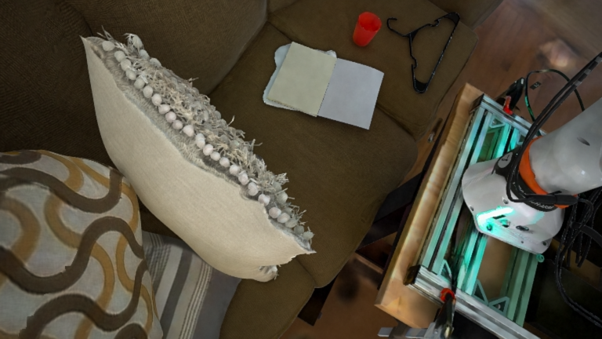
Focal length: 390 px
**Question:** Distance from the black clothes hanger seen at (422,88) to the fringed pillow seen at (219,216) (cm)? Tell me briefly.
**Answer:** Close to 91.1 centimeters.

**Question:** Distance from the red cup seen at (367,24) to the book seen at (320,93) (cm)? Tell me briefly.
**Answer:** Close to 31.6 centimeters.

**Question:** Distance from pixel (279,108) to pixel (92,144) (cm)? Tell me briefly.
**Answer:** Close to 50.9 centimeters.

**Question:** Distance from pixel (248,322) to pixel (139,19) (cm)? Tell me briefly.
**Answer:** Close to 68.7 centimeters.

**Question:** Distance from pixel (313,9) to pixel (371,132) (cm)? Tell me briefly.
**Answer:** Close to 47.4 centimeters.

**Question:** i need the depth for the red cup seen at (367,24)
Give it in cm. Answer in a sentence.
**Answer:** It's about 125.8 centimeters away.

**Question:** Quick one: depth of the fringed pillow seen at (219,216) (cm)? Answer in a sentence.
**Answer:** That's 57.5 centimeters.

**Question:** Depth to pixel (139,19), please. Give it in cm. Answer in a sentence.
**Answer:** That's 79.4 centimeters.

